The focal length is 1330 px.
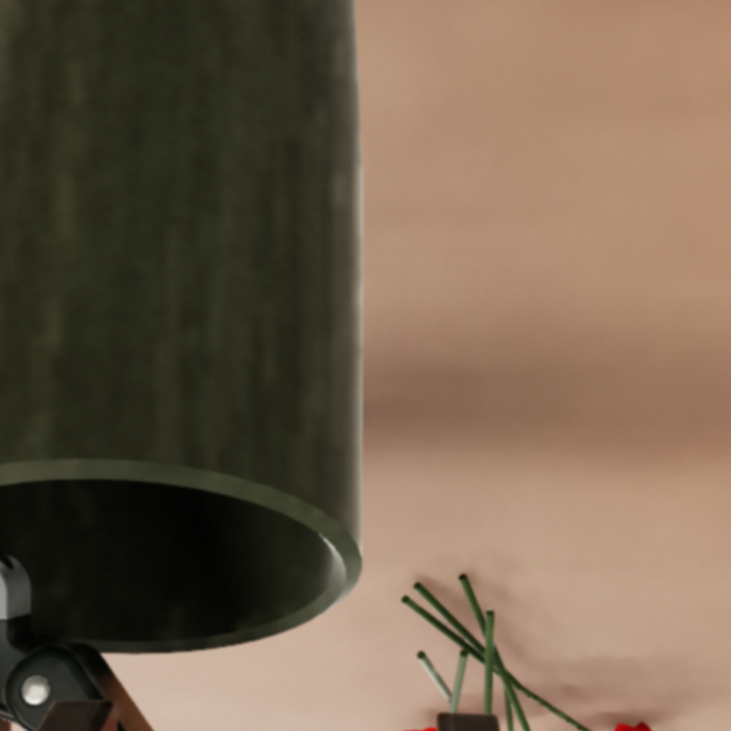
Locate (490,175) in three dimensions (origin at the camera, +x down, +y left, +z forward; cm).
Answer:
(-8.5, -5.6, 59.8)

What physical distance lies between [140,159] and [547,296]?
460mm

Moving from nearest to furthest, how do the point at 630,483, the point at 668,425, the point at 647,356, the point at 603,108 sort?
the point at 603,108
the point at 647,356
the point at 668,425
the point at 630,483

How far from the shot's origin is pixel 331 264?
254 mm

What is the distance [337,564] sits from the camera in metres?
0.246

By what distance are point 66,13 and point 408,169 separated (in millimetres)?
348

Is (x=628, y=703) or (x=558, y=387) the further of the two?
(x=628, y=703)

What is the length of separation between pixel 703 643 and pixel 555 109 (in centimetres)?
65.1

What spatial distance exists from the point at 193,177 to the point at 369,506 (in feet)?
2.154

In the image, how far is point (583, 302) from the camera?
0.682 metres

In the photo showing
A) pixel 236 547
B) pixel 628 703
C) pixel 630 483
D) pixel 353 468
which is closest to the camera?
pixel 353 468

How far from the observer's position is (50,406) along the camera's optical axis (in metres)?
0.213

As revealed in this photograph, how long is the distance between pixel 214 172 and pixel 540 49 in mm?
320

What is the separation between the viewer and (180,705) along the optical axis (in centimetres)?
122.5

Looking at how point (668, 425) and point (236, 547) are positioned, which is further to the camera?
point (668, 425)

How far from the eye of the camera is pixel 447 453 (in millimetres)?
820

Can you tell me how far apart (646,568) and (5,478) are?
806 millimetres

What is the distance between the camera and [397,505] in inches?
34.64

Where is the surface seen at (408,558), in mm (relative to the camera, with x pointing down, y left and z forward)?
(136, -30, 951)

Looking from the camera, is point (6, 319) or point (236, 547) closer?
point (6, 319)

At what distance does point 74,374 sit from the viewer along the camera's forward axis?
0.216 metres

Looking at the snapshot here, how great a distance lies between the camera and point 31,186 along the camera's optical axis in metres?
0.236

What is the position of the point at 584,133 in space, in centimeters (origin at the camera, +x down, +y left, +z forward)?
(-10.1, -9.5, 57.4)
